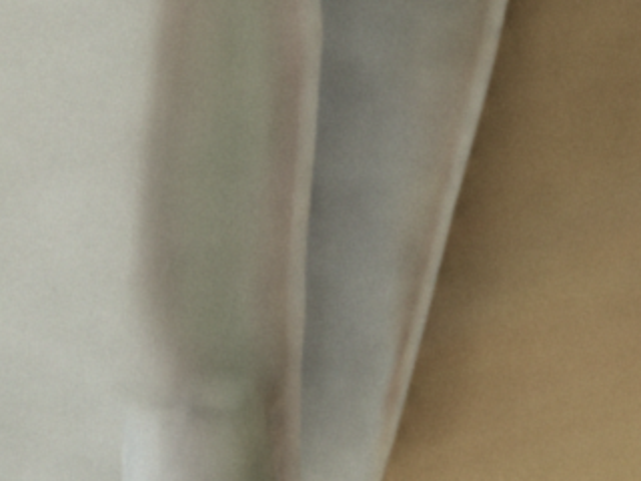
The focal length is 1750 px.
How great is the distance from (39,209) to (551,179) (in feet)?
0.338

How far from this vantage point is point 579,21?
0.170m

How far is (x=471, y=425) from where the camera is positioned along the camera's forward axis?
0.207 metres

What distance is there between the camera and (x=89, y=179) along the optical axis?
87mm

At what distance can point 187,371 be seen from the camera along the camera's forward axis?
9.3cm

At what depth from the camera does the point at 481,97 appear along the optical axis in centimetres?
15.6

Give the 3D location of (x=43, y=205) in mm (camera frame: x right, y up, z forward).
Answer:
(-14, 2, 87)

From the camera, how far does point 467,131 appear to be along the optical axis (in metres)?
0.157

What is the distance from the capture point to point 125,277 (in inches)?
3.54

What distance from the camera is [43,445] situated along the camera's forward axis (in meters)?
0.096

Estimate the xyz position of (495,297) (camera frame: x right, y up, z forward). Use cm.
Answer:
(1.9, -0.6, 19.4)

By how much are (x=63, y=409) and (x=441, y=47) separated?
0.215 ft

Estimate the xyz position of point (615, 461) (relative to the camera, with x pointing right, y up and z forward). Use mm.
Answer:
(35, -27, 213)

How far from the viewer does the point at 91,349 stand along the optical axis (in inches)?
3.61
